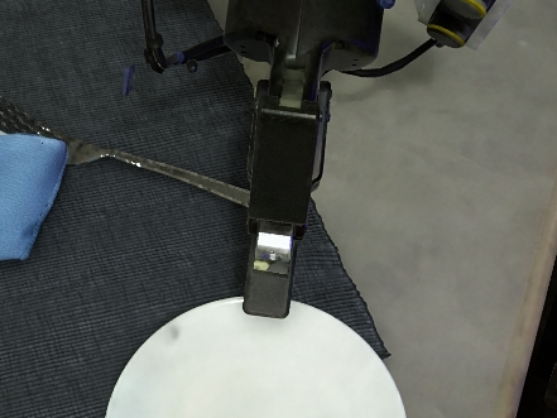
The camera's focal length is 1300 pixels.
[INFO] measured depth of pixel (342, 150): 84 cm.
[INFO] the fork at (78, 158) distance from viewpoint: 81 cm.
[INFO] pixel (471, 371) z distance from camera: 72 cm.
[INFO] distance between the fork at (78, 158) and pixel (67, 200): 4 cm.
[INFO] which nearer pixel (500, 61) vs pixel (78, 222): Pixel (78, 222).
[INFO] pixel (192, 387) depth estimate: 61 cm.
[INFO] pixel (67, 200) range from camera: 79 cm.
